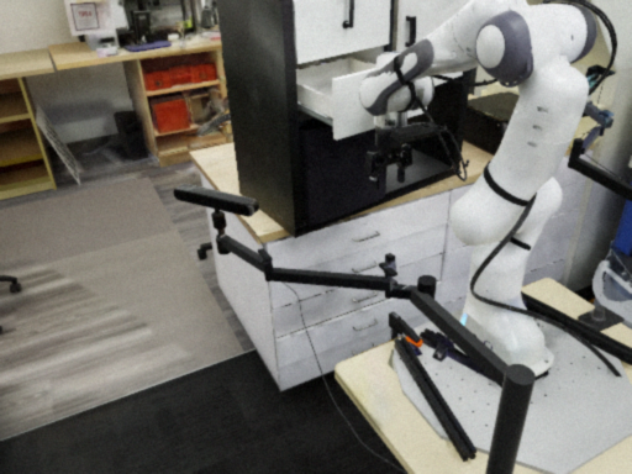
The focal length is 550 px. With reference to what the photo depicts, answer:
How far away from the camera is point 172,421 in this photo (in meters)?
2.247

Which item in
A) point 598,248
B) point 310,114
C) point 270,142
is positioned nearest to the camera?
point 310,114

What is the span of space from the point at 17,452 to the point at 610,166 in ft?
9.132

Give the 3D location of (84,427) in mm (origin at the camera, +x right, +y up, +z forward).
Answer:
(-947, -780, 2238)

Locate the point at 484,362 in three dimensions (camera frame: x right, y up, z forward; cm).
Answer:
(26.2, -19.5, 85.1)

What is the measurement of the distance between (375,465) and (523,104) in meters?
1.544

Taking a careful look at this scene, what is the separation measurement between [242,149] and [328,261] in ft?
1.653

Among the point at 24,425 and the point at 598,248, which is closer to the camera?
the point at 24,425

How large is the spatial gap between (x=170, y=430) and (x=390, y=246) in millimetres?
1152

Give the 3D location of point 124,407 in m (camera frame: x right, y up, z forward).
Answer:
(-0.813, -0.724, 2.318)

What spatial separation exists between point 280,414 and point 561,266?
1544 millimetres

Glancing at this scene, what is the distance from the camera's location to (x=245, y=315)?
244.7 centimetres

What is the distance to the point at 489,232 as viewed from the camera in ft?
3.375

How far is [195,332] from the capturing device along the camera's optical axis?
106.57 inches

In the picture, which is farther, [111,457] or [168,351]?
[168,351]

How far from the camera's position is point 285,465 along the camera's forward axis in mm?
2045

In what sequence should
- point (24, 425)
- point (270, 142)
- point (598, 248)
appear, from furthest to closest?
point (598, 248) > point (24, 425) > point (270, 142)

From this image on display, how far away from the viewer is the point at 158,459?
2093 millimetres

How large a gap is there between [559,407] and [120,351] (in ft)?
6.813

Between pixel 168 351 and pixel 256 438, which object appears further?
pixel 168 351

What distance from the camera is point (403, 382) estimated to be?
1.210m

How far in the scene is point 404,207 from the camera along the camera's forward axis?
2041 millimetres

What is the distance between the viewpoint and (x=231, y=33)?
1.684 metres
